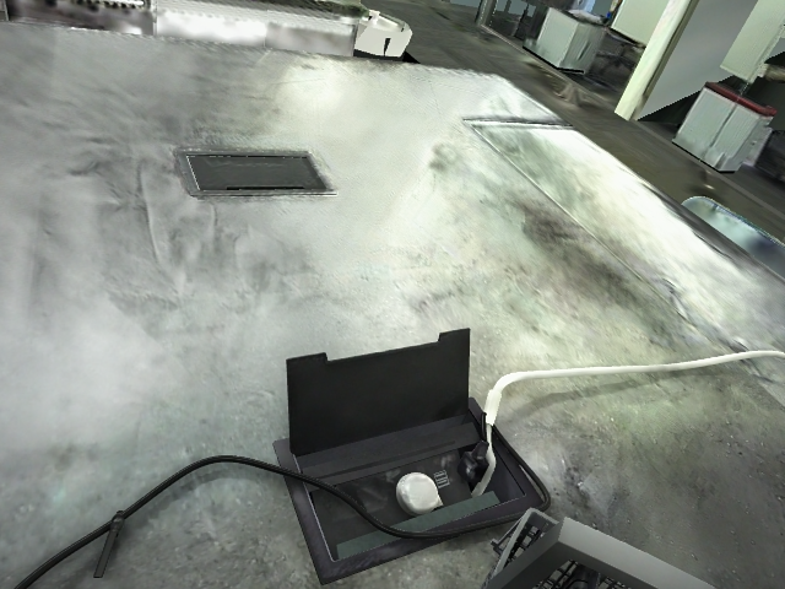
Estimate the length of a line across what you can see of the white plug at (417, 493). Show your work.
Physical span ≈ 3.8 cm
Endpoints: (397, 501), (435, 487)
Span in pixels = √((435 - 397)² + (501 - 487)²) = 40 px
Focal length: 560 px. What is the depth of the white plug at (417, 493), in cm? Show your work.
Depth = focal length · physical span / span in pixels = 560 · 3.8 / 40 = 53.2 cm
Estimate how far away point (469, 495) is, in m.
0.557
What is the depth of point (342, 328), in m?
0.663
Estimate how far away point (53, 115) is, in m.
0.884
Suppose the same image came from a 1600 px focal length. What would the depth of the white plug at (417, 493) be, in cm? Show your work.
Depth = focal length · physical span / span in pixels = 1600 · 3.8 / 40 = 152.0 cm
